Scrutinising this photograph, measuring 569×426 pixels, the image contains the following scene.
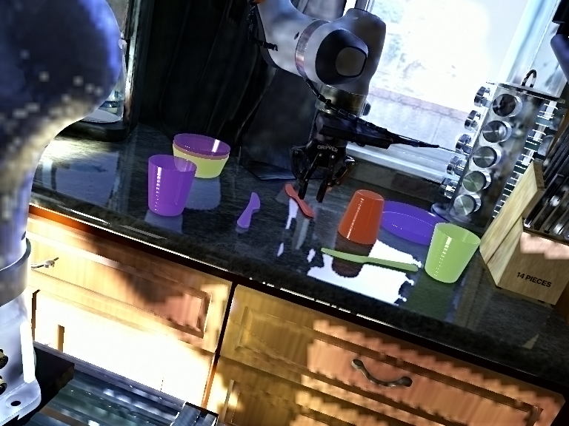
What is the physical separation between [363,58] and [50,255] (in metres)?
0.627

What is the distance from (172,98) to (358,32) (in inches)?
25.63

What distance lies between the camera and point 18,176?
1.210 ft

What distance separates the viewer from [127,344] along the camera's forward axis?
32.49 inches

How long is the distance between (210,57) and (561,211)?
86.1 cm

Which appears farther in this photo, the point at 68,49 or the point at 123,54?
the point at 123,54

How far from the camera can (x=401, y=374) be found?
72.4 cm

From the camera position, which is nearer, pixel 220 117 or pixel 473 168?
pixel 473 168

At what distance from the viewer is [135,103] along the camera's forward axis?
111.1 cm

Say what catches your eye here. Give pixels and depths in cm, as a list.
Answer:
- purple cup (173, 173): 71.7 cm
- orange cup (369, 209): 84.0 cm
- drawer (65, 249): 78.9 cm
- green cup (450, 248): 75.6 cm

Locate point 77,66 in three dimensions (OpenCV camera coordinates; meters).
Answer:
(-0.134, -0.095, 0.301)

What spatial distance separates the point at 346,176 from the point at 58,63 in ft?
2.233

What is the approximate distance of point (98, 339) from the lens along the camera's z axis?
2.787ft

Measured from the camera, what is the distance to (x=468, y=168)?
1057mm

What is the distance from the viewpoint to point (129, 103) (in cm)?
104.8

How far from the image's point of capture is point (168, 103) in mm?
1263

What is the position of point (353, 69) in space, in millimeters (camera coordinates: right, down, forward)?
(112, -234, 757)

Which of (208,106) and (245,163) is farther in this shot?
(208,106)
